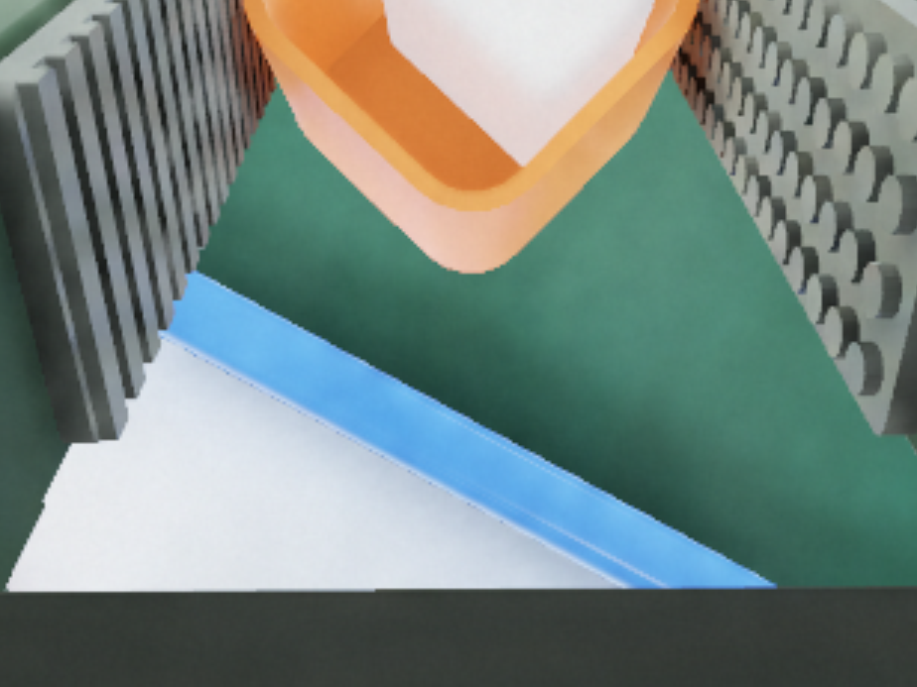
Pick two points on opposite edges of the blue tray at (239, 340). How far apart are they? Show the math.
Real size ≈ 1.2 cm
Edge pixels: (447, 490), (482, 426)
Size in pixels = √((482 - 447)² + (490 - 426)²) = 73 px
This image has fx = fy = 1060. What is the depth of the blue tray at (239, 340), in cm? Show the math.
Depth = focal length × real size / size in pixels = 1060 × 1.2 / 73 = 17.4 cm
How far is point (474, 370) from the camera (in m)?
0.20
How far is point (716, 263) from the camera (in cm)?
20.0
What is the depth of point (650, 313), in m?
0.20
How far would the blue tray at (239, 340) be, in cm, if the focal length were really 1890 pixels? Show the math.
Depth = focal length × real size / size in pixels = 1890 × 1.2 / 73 = 31.1 cm
